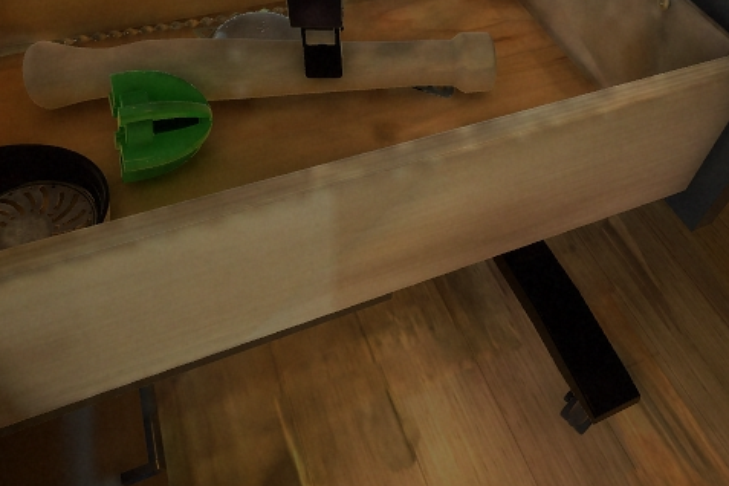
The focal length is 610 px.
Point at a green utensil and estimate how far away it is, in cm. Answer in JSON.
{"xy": [153, 107], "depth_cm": 31.2}
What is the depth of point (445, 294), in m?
0.982
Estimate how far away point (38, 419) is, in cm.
28.1
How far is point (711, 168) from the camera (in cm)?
36.6
